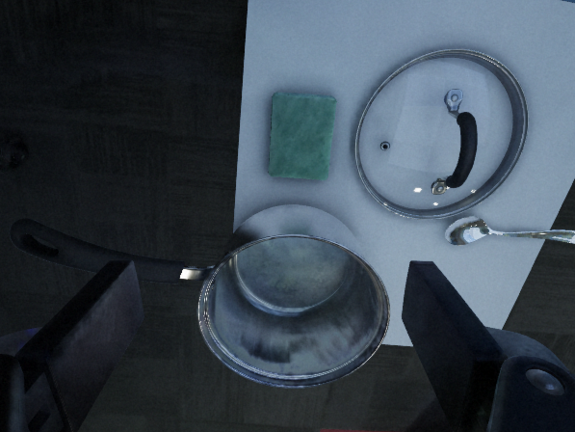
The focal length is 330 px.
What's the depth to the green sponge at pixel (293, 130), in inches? 12.5 inches.
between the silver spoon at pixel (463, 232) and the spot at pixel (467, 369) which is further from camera The farther one is the silver spoon at pixel (463, 232).
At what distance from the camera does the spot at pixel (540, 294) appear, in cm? Roughly 117.1 centimeters from the viewpoint.
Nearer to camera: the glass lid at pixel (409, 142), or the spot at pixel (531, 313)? The glass lid at pixel (409, 142), I think.
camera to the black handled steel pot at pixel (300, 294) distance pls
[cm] Approximately 41.1 centimeters.
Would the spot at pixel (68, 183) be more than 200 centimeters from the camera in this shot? no
